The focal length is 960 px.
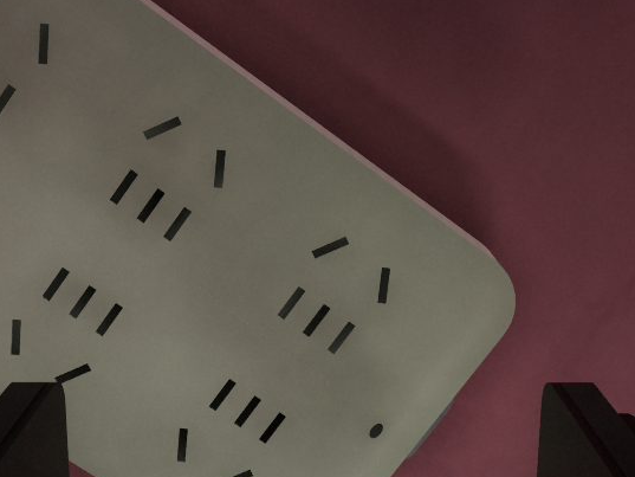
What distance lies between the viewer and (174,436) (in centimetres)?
20.8

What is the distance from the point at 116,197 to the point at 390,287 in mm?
60

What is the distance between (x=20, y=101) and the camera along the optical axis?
19.3 centimetres

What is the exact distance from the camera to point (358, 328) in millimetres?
203

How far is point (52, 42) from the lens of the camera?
190 mm

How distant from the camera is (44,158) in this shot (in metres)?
0.195

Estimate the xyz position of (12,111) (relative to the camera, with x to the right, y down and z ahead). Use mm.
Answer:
(-61, -25, 193)

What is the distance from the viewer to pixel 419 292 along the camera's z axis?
20.2cm

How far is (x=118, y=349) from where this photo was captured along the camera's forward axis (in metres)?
0.204

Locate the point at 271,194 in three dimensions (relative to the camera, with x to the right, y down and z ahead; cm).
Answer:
(-0.9, -0.9, 19.7)

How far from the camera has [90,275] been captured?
0.658 feet

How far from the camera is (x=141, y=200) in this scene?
19.7 cm

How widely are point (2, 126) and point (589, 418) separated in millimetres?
127

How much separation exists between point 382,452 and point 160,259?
2.52 inches

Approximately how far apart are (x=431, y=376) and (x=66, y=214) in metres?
0.084

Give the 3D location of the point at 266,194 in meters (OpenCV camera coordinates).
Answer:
(-0.010, -0.009, 0.197)
